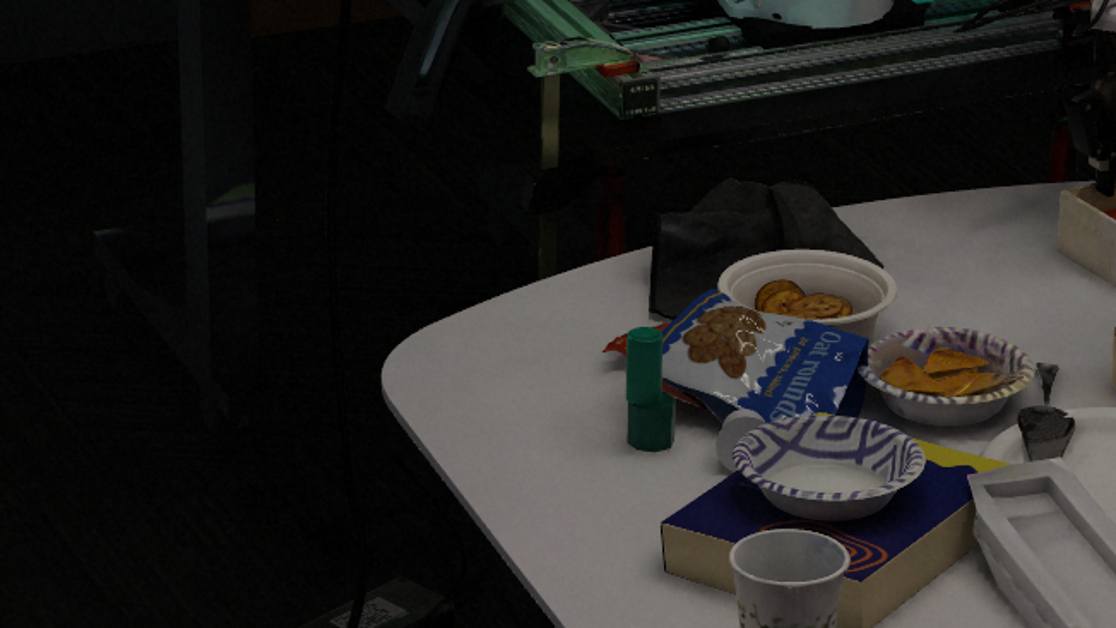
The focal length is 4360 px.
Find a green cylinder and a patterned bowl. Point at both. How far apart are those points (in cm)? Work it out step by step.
Green cylinder: at (641, 385), depth ≈ 359.4 cm
Patterned bowl: at (820, 471), depth ≈ 349.5 cm
Difference in the image plane ≈ 16.6 cm
Depth difference = 359.4 - 349.5 = 9.9 cm
Distance = √(difference in the image plane² + depth difference²) = √(16.6² + 9.9²) = 19.3 cm
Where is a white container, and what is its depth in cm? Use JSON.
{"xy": [1029, 512], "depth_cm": 347.4}
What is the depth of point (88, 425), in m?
5.269
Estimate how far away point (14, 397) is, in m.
5.328
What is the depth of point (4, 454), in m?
5.192
